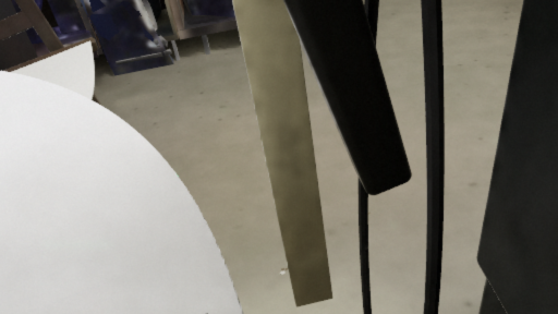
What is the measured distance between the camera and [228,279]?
0.215 meters

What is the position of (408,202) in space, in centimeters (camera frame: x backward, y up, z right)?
(-126.2, -12.1, 34.4)

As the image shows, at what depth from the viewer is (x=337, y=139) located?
152.5cm

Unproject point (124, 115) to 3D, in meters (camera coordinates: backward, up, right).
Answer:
(-1.821, 0.161, -0.593)

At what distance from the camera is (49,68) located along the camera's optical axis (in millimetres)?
1227

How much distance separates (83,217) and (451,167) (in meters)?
1.243

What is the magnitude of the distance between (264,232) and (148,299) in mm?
1038

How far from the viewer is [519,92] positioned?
0.112 metres

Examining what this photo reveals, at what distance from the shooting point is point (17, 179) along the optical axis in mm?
295

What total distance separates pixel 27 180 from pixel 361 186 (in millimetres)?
204

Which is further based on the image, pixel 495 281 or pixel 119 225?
pixel 119 225

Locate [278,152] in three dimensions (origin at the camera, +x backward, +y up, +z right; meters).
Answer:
(-0.185, 0.002, 0.000)

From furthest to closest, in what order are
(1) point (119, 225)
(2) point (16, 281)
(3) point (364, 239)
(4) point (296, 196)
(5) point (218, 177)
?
(5) point (218, 177) > (3) point (364, 239) > (1) point (119, 225) > (2) point (16, 281) > (4) point (296, 196)

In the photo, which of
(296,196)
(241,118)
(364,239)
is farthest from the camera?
(241,118)

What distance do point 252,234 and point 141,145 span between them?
3.129 ft

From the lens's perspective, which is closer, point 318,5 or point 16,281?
point 318,5

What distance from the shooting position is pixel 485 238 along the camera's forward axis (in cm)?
14.5

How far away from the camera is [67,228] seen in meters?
0.254

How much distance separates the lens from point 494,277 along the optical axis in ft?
0.471

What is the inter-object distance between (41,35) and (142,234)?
1.197m

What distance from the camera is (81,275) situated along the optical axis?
227 mm

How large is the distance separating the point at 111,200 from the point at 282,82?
149 millimetres
